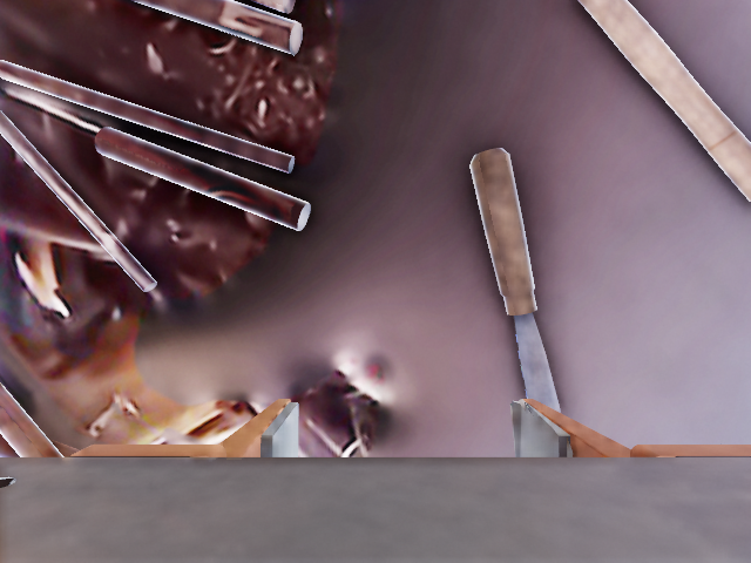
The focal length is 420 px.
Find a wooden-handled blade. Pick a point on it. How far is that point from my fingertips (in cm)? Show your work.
Where the fingertips would meet: pixel (406, 440), depth ≈ 13.9 cm
Wooden-handled blade: pixel (520, 275), depth ≈ 29.7 cm
Ahead = object depth - fingertip depth = 29.7 - 13.9 = 15.8 cm
Right of the fingertips ≈ 9.3 cm
Down from the fingertips ≈ -5.8 cm
Distance = sqrt(ahead^2 + right^2 + down^2) = sqrt(15.8^2 + 9.3^2 + (-5.8)^2) = 19.2 cm
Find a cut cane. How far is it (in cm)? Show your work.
Pixel: (234, 192)
Edges: (95, 136), (307, 218)
Span in the image = sqrt((307 - 95)^2 + (218 - 136)^2) = 227 px
True span ≈ 18.6 cm
Depth = focal length * true span / span in the image = 420 * 18.6 / 227 = 34.4 cm
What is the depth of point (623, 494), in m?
0.05
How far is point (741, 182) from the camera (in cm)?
28.6
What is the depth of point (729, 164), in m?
0.28
